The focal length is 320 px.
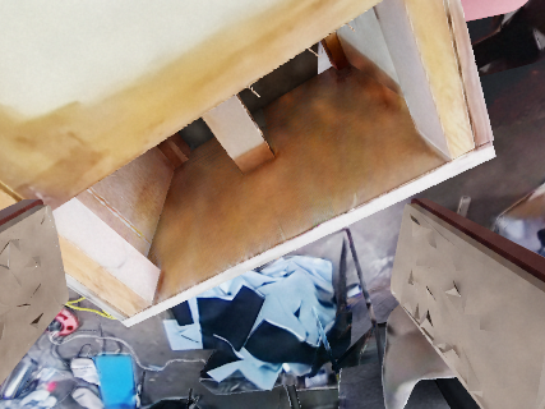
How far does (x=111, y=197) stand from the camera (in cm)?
42.4

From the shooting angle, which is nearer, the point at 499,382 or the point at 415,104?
the point at 499,382

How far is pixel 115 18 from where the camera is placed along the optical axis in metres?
0.20

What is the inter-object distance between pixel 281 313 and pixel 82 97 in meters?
1.57

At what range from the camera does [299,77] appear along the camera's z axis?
2.028ft

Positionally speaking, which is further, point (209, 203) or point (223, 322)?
point (223, 322)

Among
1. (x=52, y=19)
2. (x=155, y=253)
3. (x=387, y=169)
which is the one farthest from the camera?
(x=155, y=253)

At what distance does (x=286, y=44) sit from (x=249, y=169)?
0.25 meters

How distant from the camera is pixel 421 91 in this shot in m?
0.26

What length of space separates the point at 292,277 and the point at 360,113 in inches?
50.23

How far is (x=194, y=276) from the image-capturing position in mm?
346

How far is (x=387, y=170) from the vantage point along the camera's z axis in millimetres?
314

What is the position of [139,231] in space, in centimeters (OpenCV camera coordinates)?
(-18.5, 3.8, 44.2)

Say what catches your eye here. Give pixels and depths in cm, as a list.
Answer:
- fabric offcuts [289,297]: 162.4 cm

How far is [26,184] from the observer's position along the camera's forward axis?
0.26 metres

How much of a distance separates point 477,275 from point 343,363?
168.5cm

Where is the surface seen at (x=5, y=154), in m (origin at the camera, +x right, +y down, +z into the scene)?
(-0.204, -0.039, 0.240)

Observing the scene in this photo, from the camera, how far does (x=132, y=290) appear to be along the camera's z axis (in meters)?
0.33
